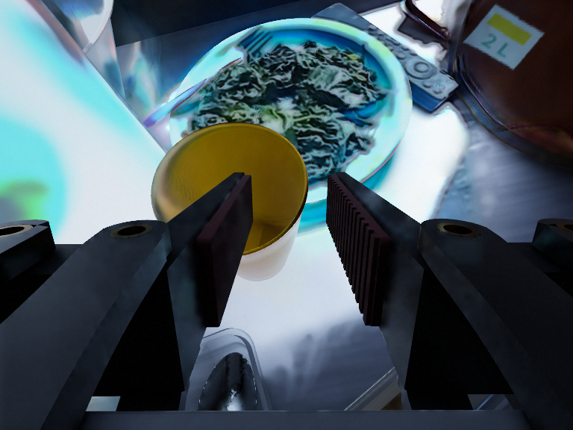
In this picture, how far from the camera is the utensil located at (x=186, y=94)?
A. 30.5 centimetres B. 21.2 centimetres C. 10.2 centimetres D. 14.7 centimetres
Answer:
A
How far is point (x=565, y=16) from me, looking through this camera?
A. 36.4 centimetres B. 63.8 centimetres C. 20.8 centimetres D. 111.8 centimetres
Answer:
C
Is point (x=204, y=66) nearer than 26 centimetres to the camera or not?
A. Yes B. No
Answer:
B
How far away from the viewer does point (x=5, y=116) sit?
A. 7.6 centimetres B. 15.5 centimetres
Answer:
A
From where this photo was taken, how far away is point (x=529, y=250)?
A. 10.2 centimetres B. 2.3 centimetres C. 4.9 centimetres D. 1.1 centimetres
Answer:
C
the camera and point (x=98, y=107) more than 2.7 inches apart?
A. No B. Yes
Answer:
B
